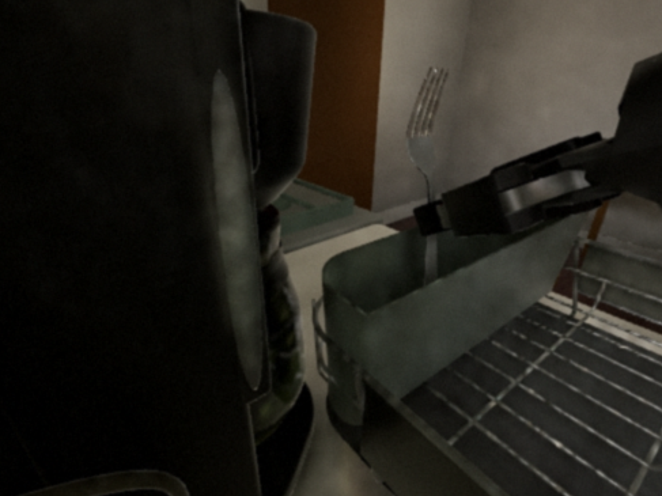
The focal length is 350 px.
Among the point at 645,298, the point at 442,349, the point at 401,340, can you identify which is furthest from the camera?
the point at 645,298

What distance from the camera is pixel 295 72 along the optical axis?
0.555 ft

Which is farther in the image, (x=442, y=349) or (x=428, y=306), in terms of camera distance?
(x=442, y=349)

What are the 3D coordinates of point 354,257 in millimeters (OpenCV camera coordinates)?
(17, 7, 267)

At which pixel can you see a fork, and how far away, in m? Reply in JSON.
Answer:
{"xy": [415, 150], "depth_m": 0.246}

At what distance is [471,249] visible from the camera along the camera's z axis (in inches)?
14.63

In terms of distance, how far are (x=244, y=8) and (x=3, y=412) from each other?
169 millimetres

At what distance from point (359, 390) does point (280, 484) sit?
0.093m

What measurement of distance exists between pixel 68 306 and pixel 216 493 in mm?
144

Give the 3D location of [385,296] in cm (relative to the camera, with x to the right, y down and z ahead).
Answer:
(4.7, 4.2, 30.5)

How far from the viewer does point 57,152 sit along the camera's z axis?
0.099 metres

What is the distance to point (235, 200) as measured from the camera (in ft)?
0.453

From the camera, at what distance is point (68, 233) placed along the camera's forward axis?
0.354ft

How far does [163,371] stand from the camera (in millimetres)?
147

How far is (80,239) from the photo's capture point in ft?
0.363

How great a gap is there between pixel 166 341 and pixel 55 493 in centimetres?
5.5

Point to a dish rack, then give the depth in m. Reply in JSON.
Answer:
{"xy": [390, 459], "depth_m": 0.197}

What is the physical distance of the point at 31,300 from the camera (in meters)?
0.108

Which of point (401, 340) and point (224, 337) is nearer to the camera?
point (224, 337)
